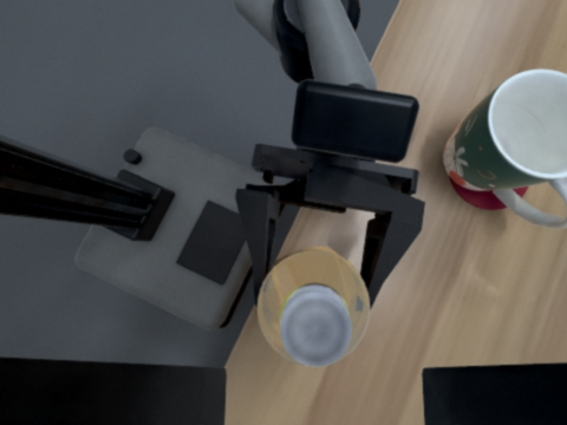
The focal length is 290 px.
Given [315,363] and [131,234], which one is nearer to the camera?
[315,363]

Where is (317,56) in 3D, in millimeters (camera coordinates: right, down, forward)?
(22, -98, 178)

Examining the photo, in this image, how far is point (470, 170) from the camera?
242 millimetres

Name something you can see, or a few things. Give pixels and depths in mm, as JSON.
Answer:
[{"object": "green white mug", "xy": [553, 105], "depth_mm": 224}]

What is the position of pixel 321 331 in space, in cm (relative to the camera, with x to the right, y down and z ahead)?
(1.6, 4.7, 11.2)

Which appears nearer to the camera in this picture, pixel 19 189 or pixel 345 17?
pixel 345 17

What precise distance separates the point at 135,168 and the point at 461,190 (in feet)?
2.841

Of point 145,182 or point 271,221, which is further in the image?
point 145,182

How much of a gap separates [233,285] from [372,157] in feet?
2.556

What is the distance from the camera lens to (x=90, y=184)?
21.91 inches

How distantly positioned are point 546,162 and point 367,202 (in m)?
0.201

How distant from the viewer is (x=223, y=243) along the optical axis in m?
0.826

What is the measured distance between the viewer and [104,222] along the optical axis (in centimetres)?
63.6

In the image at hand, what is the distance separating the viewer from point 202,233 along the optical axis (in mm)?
835

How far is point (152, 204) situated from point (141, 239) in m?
0.098

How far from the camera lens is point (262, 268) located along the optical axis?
7.17 inches

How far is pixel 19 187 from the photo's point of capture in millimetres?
442

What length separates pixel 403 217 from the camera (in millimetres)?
160
